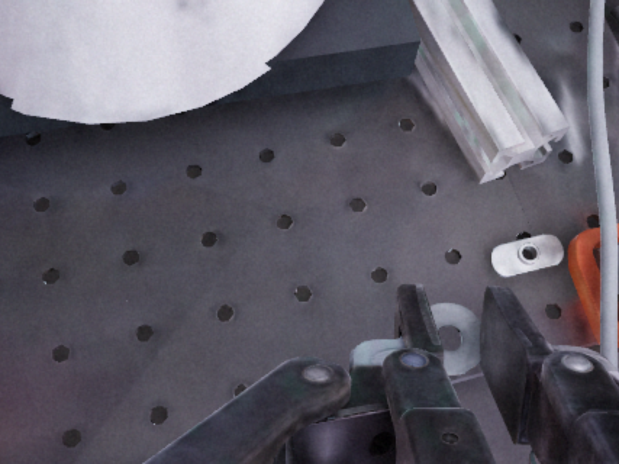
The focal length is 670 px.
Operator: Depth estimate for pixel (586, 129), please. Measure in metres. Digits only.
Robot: 0.235
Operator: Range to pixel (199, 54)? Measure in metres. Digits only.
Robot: 0.183
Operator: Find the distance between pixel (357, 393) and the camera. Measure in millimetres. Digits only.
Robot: 124
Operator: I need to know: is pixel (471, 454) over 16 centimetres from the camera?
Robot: No
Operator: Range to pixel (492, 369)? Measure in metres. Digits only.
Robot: 0.158
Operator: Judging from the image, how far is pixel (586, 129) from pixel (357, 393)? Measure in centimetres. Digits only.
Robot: 15.7
